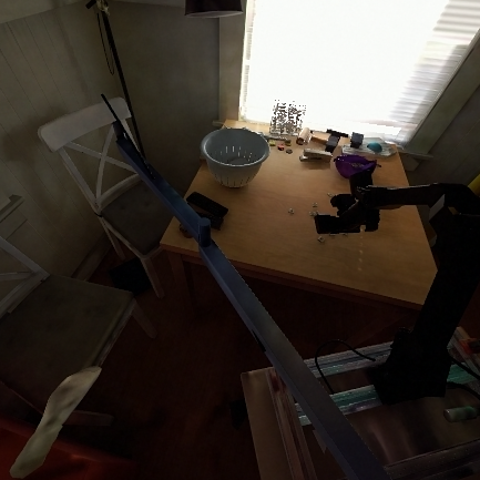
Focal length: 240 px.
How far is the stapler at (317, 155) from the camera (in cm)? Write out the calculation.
Real size ≈ 12.9 cm
Edge pixels: (303, 155), (332, 156)
Apparent size = sqrt((332 - 303)^2 + (156 - 155)^2) = 29 px
Distance = focal length * real size / apparent size = 240 * 12.9 / 29 = 106.8 cm
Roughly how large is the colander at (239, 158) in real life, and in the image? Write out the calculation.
Real size ≈ 25.3 cm
Edge pixels: (212, 131), (256, 175)
Apparent size = sqrt((256 - 212)^2 + (175 - 131)^2) = 62 px
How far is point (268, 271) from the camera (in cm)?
78.0
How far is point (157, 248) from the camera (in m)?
1.162
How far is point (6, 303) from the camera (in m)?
0.892
